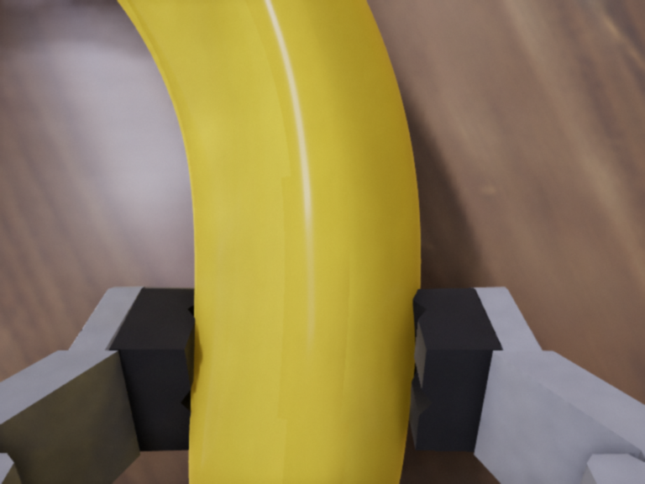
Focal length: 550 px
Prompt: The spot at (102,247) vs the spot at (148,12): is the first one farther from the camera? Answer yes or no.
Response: yes

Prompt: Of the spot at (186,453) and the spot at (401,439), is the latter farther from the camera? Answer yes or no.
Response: no

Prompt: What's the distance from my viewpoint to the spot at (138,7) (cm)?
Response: 8 centimeters

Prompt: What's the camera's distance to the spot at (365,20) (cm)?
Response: 8 centimeters

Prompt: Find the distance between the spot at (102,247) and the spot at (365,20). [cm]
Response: 9 centimeters

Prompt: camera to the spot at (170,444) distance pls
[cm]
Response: 8 centimeters

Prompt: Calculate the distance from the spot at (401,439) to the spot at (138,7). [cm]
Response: 7 centimeters

